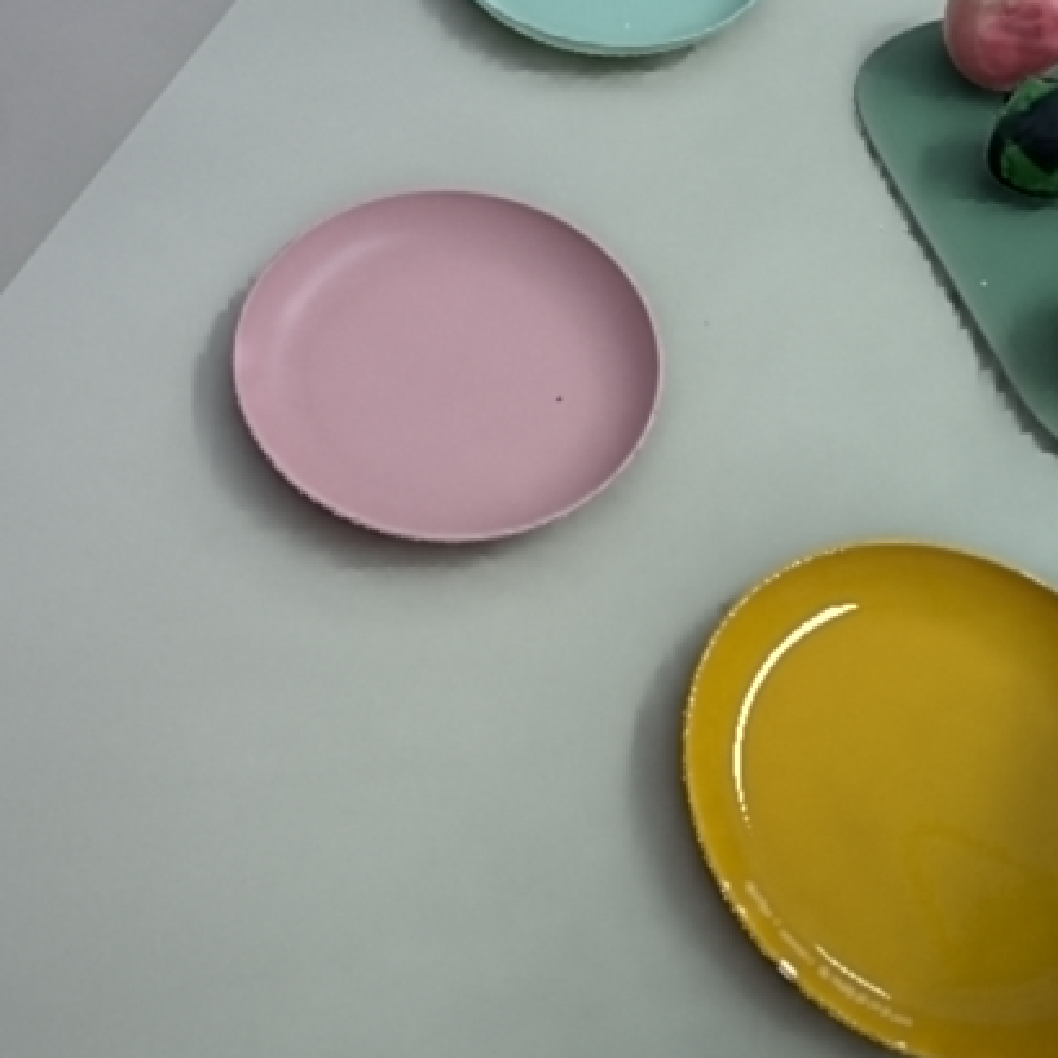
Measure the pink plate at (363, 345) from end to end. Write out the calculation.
True size ≈ 19.1 cm
Endpoints: (233, 366), (662, 366)
Size in pixels = 662 - 233 = 429 px
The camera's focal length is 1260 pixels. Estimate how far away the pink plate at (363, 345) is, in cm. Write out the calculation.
Distance from the camera = focal length × true size / size in pixels = 1260 × 19.1 / 429 = 56.1 cm
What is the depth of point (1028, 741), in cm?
48.5
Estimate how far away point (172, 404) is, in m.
0.568
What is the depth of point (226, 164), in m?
0.649
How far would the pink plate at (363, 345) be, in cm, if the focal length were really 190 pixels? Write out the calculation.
Distance from the camera = focal length × true size / size in pixels = 190 × 19.1 / 429 = 8.5 cm
